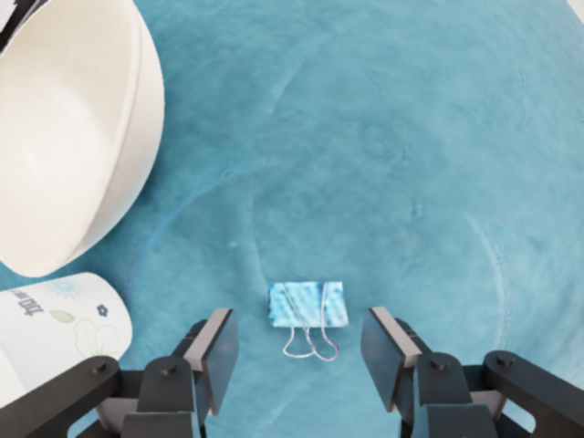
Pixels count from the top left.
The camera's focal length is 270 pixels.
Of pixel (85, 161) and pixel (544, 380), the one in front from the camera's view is pixel (544, 380).
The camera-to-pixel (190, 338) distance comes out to 76 mm.
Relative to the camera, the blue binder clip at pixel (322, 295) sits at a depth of 111 mm.
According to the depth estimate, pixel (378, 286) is 116 mm from the camera.
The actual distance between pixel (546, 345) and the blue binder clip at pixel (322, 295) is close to 190 mm.
